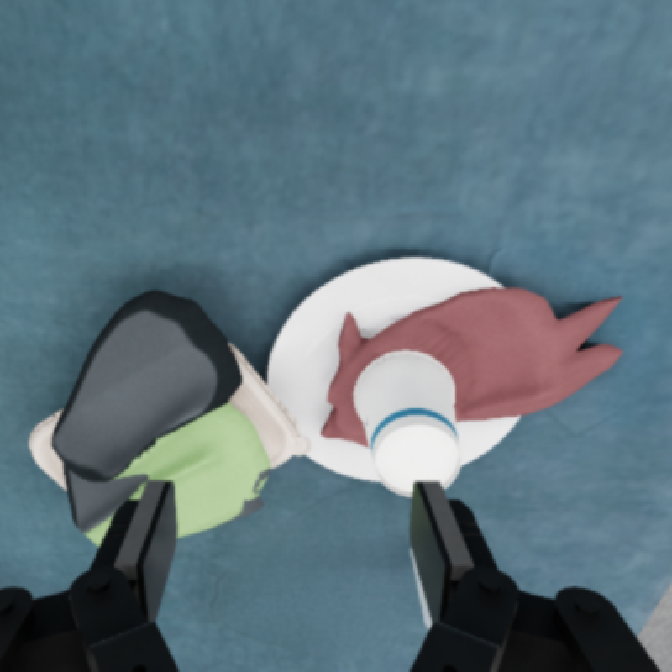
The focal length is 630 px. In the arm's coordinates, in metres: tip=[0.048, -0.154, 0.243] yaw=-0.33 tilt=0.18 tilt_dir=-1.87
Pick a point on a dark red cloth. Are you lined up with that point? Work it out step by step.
Dark red cloth: at (530, 346)
Going straight down, the gripper lands at: (290, 199)
Offset right in the image: about 0.169 m
Offset up in the image: about -0.099 m
Image right, in the arm's axes = (cos(yaw), sin(yaw)) = (cos(-0.33), sin(-0.33)) = (0.946, -0.324)
Image up, in the arm's axes = (-sin(yaw), cos(yaw)) = (0.324, 0.946)
Move = offset right * image right + offset up * image up = 0.169 * (0.946, -0.324) + (-0.099) * (0.324, 0.946) = (0.128, -0.148) m
New position = tip + move = (0.048, -0.154) + (0.128, -0.148) = (0.176, -0.302) m
Distance to move = sqrt(0.128^2 + (-0.148)^2) = 0.196 m
Lined up (within 0.02 m)? 0.196 >= 0.02, so no
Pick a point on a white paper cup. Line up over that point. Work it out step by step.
White paper cup: at (425, 425)
Going straight down, the gripper lands at: (290, 199)
Offset right in the image: about 0.077 m
Offset up in the image: about -0.095 m
Image right, in the arm's axes = (cos(yaw), sin(yaw)) = (cos(-0.33), sin(-0.33)) = (0.946, -0.324)
Image up, in the arm's axes = (-sin(yaw), cos(yaw)) = (0.324, 0.946)
Move = offset right * image right + offset up * image up = 0.077 * (0.946, -0.324) + (-0.095) * (0.324, 0.946) = (0.042, -0.115) m
New position = tip + move = (0.048, -0.154) + (0.042, -0.115) = (0.090, -0.269) m
Distance to move = sqrt(0.042^2 + (-0.115)^2) = 0.122 m
Lined up before moving (within 0.02 m)? 0.122 >= 0.02, so no
